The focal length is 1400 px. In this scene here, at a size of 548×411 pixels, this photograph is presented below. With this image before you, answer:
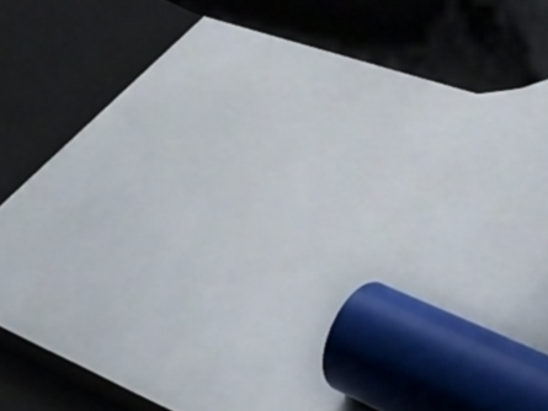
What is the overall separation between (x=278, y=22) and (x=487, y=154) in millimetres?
141

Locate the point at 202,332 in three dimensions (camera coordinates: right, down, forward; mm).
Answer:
(-10, 17, 193)

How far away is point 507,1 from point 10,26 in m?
0.209

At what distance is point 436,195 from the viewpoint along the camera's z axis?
0.204 metres

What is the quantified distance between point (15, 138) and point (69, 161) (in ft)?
0.066

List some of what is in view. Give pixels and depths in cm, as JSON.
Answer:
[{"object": "thin blue cylinder", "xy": [404, 377], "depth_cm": 16.5}]

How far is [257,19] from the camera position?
71mm

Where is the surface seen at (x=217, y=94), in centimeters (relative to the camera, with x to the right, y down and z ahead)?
(-0.9, -1.8, 22.9)

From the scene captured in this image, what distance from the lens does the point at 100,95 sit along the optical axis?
243 millimetres

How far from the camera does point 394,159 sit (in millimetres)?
210

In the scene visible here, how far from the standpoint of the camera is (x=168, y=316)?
0.196 m

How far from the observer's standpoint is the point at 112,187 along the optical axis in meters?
0.217

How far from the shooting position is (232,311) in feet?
0.638

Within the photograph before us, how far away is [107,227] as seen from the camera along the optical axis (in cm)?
21.1

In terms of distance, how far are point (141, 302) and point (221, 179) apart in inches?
1.01
